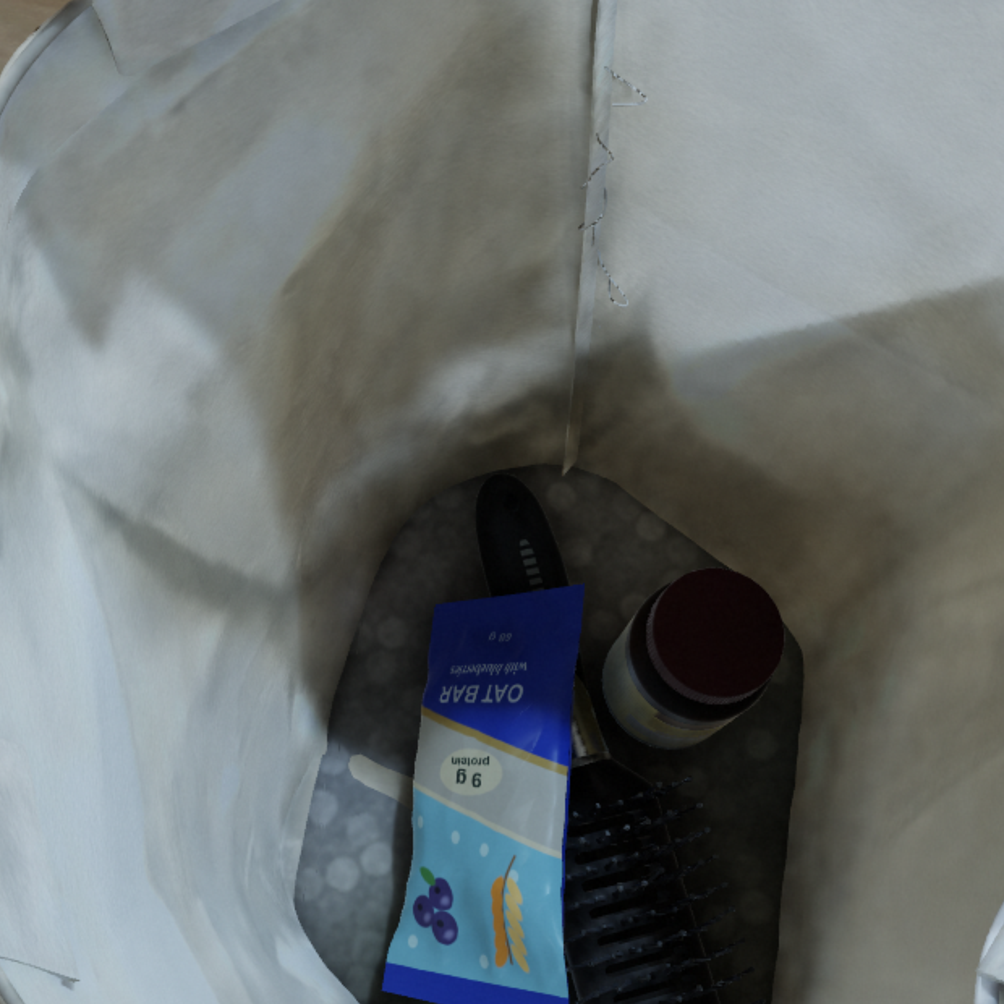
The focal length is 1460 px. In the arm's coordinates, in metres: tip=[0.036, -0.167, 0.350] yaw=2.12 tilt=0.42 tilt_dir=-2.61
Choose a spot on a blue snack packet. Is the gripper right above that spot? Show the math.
Blue snack packet: at (472, 881)
Where the gripper would land: (358, 943)
Error right in the picture ≈ 0.037 m
Error up in the picture ≈ 0.018 m
Picture right, in the arm's axes = (cos(yaw), sin(yaw)) = (cos(2.12), sin(2.12)) = (-0.522, 0.853)
Picture up, in the arm's axes = (-sin(yaw), cos(yaw)) = (-0.853, -0.522)
Move = error right × picture right + error up × picture up = 0.037 × (-0.522, 0.853) + 0.018 × (-0.853, -0.522) = (-0.035, 0.022) m
Target = tip + move = (0.036, -0.167) + (-0.035, 0.022) = (0.001, -0.145) m
Distance to move = √((-0.035)² + 0.022²) = 0.041 m
Lined up (within 0.02 m)? 0.041 ≥ 0.02, so no
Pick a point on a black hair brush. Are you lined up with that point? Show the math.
Black hair brush: at (617, 782)
Where the gripper would land: (358, 943)
Error right in the picture ≈ 0.089 m
Error up in the picture ≈ 0.051 m
Picture right, in the arm's axes = (cos(yaw), sin(yaw)) = (cos(2.12), sin(2.12)) = (-0.522, 0.853)
Picture up, in the arm's axes = (-sin(yaw), cos(yaw)) = (-0.853, -0.522)
Move = error right × picture right + error up × picture up = 0.089 × (-0.522, 0.853) + 0.051 × (-0.853, -0.522) = (-0.090, 0.049) m
Target = tip + move = (0.036, -0.167) + (-0.090, 0.049) = (-0.054, -0.118) m
Distance to move = √((-0.090)² + 0.049²) = 0.102 m
Lined up (within 0.02 m)? 0.102 ≥ 0.02, so no
